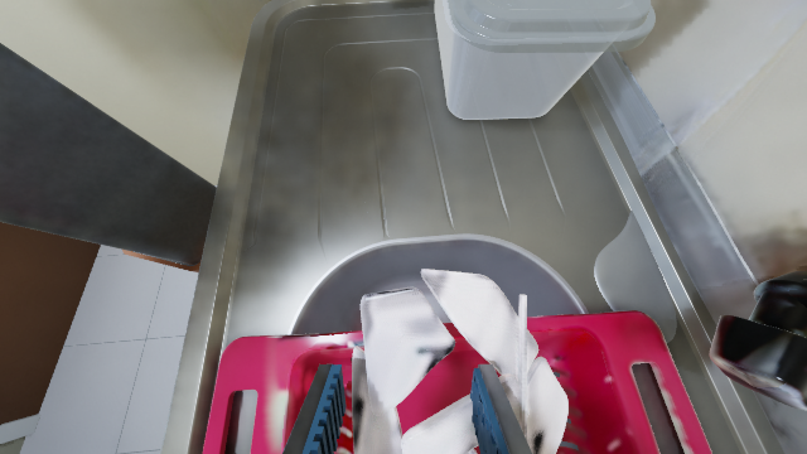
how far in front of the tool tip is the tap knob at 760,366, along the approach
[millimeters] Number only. 37
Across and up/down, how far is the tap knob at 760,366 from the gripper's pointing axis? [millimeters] right by 218, then down by 32
